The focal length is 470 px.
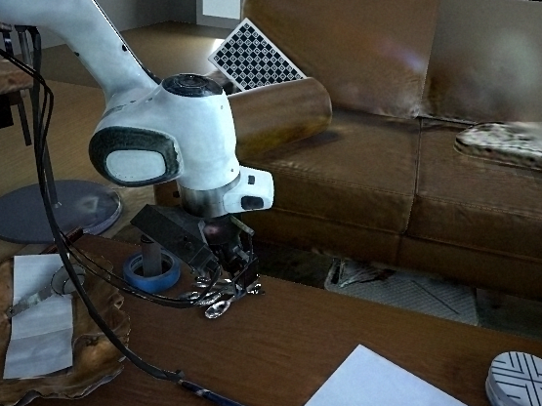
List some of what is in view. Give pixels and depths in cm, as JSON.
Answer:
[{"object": "brown cylinder", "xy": [270, 121], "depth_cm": 126.1}, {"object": "white paper", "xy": [25, 356], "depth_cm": 63.2}, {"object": "dark pen", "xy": [214, 397], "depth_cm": 61.0}]

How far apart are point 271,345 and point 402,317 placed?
0.755 feet

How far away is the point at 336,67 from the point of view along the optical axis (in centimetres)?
164.3

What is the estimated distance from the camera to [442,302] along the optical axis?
140.1 centimetres

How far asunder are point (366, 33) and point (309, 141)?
455 mm

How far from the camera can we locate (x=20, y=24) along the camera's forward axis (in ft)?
1.692

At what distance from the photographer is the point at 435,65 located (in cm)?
159.7

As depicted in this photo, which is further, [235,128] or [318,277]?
[318,277]

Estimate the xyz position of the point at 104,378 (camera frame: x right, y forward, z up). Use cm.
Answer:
(-20.4, 58.4, -21.5)

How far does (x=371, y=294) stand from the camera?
141.6 cm

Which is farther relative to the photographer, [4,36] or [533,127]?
[533,127]

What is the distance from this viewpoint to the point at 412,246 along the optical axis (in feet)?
4.168

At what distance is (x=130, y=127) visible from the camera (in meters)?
0.558

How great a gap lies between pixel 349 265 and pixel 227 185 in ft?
3.284

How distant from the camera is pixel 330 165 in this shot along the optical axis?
4.343ft

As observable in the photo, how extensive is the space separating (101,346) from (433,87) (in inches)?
54.91

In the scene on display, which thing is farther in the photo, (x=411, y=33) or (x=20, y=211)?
(x=20, y=211)

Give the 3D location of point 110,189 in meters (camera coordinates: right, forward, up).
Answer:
(-0.645, 1.929, 0.053)
